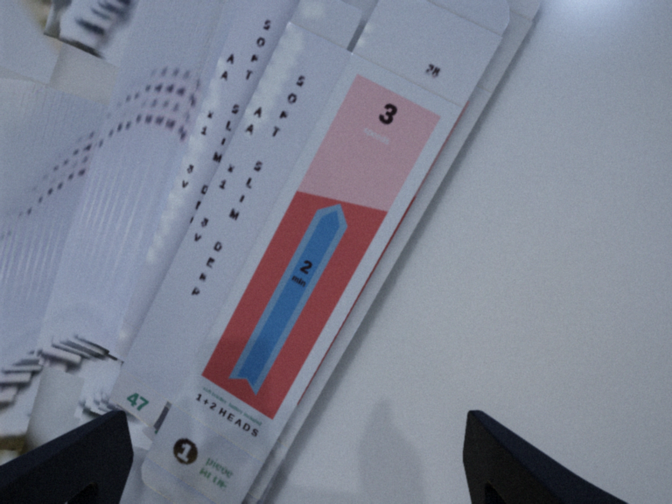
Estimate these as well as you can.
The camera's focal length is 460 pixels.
The point at (127,296) — how far ahead of the fingertips along the approach axis? A rough figure will do. Don't use digits.

eleven centimetres

Straight-line distance, gripper fingertips to the point at (63,314)? A rough figure will do. Don't use digits.

seventeen centimetres

If we only count the gripper's forward direction, how far is the point at (194,350) from the fingertips? A rough figure will do. Don't use digits.

eight centimetres

Should the hand be moved left or right to match up with the point at (194,350)?

left

